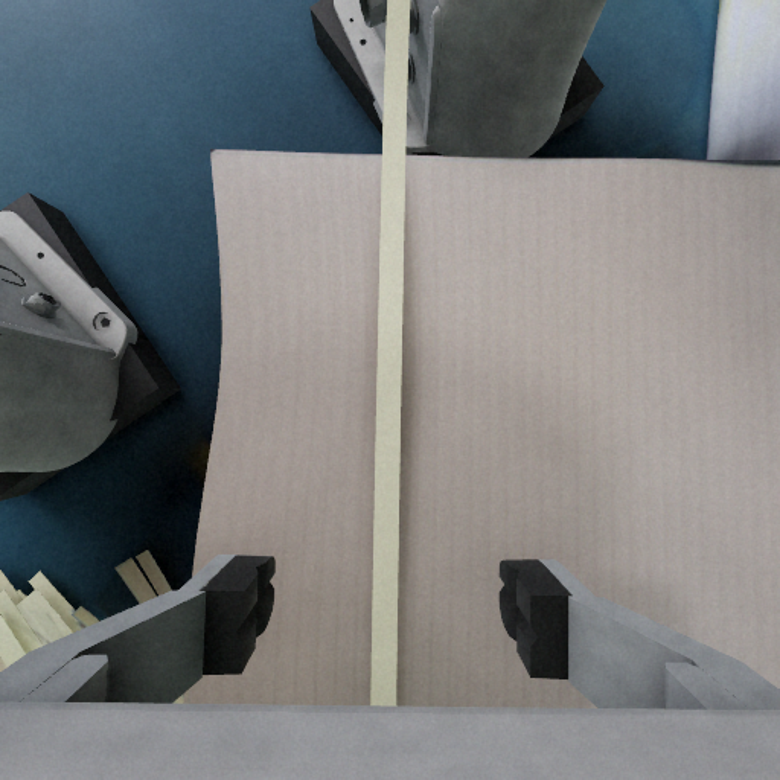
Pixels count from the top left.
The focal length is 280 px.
Question: How much should the hand move in the plane at right angles to the fingers to point right at the cream strip at x=384, y=693?
(A) left 0.1cm, then up 6.4cm (B) left 0.1cm, then down 6.4cm
Answer: (B) left 0.1cm, then down 6.4cm

Question: How far in front of the tool tip does point x=661, y=188 sit along the gripper's axis, ignoring sideways offset?
(A) 6.2cm (B) 3.5cm (C) 1.9cm
Answer: (B) 3.5cm

Question: How much reach is still needed along the approach axis to get level with the cream strips at x=134, y=576?
(A) 4.9cm (B) 9.1cm (C) 2.6cm (D) 17.0cm
Answer: (D) 17.0cm

Question: offset fingertips→point x=124, y=185, gripper frame, all three axes
(A) right 25.1cm, then up 25.6cm, then forward 18.2cm (B) right 25.1cm, then down 25.6cm, then forward 18.2cm (C) left 25.1cm, then down 25.6cm, then forward 18.2cm (D) left 25.1cm, then up 25.6cm, then forward 18.2cm
Answer: (D) left 25.1cm, then up 25.6cm, then forward 18.2cm

Question: Should the hand be moved left or right to match up with the cream strips at x=134, y=576?
(A) left (B) right
Answer: (A) left

Question: Is the gap between the fingertips and point x=463, y=23 smaller than 20cm?
(A) No (B) Yes
Answer: (A) No

Question: Do we move right or left to line up with point x=661, y=188?
(A) left (B) right
Answer: (B) right

